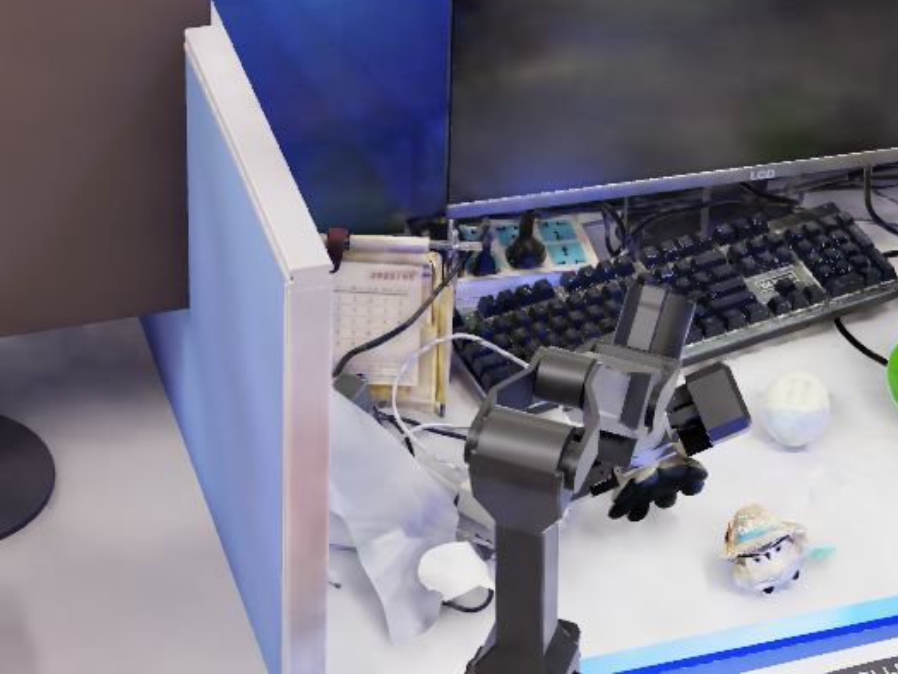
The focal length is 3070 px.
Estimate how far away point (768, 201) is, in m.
3.06
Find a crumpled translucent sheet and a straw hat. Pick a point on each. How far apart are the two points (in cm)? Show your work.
Crumpled translucent sheet: pixel (384, 527), depth: about 258.5 cm
Straw hat: pixel (784, 549), depth: about 259.9 cm
Gap across the image: about 33.7 cm
Depth gap = 259.9 - 258.5 = 1.4 cm
Straight-line distance = sqrt(gap across the image^2 + depth gap^2) = sqrt(33.7^2 + 1.4^2) = 33.7 cm
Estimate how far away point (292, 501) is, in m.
2.31
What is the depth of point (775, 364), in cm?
286.7
